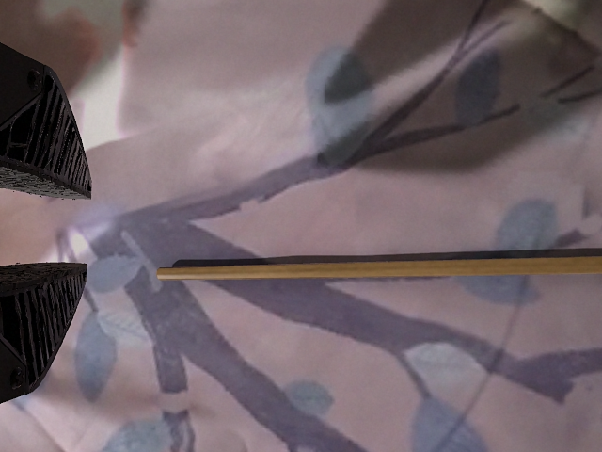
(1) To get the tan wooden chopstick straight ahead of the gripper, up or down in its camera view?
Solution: Down.
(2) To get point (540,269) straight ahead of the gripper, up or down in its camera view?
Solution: Down.
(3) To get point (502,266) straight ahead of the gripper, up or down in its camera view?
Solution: Down.
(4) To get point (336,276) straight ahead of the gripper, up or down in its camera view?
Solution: Down.
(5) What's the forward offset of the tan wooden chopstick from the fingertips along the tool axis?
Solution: Roughly 3.7 centimetres.
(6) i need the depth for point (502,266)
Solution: Roughly 22.1 centimetres.
